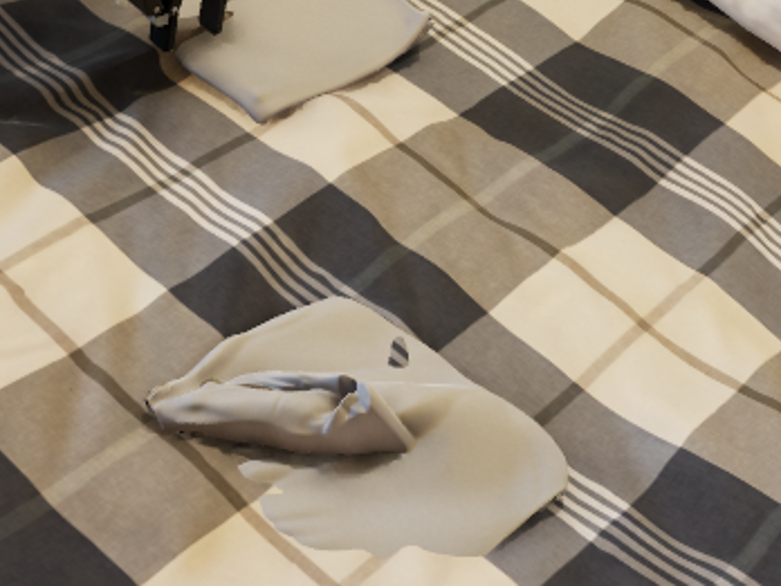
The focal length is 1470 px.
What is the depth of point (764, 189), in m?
1.154
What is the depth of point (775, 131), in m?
1.208
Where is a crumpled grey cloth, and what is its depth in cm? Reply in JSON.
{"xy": [416, 463], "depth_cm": 86.4}
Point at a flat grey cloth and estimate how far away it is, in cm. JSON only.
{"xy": [353, 30], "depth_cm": 118.5}
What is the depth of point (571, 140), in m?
1.164
